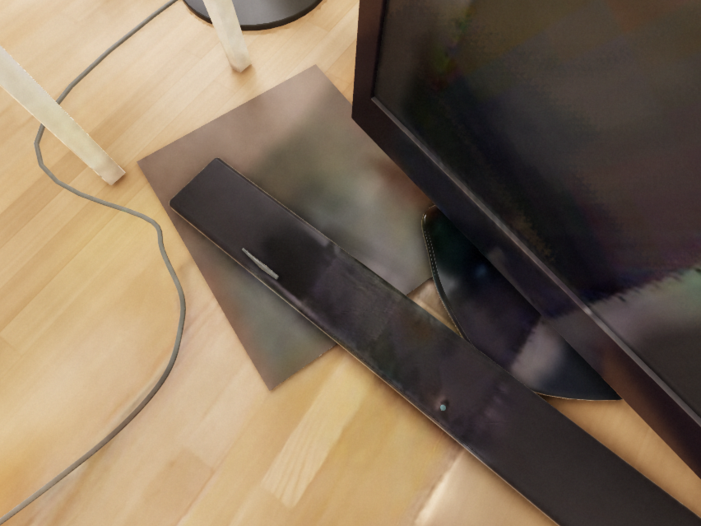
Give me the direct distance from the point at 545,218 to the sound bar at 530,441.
29.5 centimetres
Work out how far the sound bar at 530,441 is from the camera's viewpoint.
51.6 centimetres
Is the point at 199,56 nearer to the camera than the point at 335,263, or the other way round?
the point at 335,263
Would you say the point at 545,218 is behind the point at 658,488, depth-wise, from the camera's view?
no
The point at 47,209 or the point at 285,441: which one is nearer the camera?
the point at 285,441
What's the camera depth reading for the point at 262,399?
54.8 centimetres
